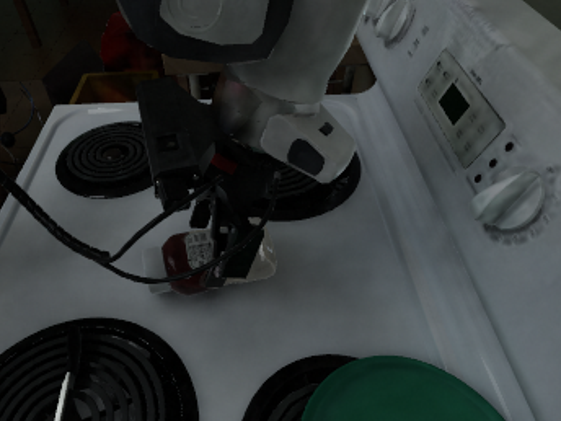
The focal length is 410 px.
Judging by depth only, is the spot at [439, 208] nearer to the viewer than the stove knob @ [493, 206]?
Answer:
Nope.
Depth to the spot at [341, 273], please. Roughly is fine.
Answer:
~20 inches.
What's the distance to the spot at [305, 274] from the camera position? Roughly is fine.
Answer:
~20 inches.
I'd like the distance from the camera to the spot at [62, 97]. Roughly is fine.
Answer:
~71 inches.
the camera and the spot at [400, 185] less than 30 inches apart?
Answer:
Yep.
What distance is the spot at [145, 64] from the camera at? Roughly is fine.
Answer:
~47 inches.
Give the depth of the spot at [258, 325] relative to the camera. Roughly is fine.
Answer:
~18 inches.
